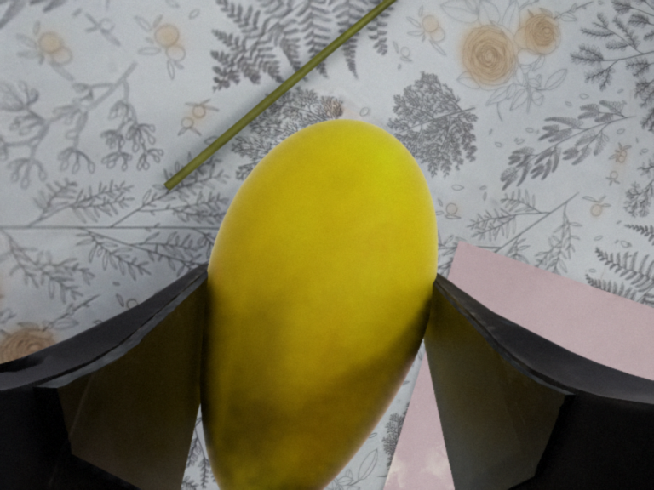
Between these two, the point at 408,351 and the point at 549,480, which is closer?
the point at 549,480

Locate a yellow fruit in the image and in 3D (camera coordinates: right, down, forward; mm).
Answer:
[321, 321], at (-1, 19, 110)

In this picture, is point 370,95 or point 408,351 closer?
point 408,351

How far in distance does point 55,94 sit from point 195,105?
7.0 cm

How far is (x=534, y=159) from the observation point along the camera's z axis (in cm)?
29.8

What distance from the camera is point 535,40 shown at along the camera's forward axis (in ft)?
0.968

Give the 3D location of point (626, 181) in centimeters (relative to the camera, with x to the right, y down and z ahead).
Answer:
(20.8, -4.4, 31.4)

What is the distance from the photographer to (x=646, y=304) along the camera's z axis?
1.053ft

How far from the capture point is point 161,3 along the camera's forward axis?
0.246m

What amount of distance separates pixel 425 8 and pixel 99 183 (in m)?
0.217

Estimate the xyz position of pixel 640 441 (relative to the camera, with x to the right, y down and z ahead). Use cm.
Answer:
(3.7, 2.3, 5.3)

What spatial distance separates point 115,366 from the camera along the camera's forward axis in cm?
7.8

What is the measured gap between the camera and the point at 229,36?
25.4cm

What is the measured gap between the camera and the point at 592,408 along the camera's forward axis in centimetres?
6.2

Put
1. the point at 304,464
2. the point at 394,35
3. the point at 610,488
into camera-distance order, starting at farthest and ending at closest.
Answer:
the point at 394,35 → the point at 304,464 → the point at 610,488

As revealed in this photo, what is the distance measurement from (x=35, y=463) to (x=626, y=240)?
0.356 metres

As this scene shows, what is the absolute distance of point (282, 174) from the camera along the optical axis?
0.403 ft

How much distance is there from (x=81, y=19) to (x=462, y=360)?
0.253 meters
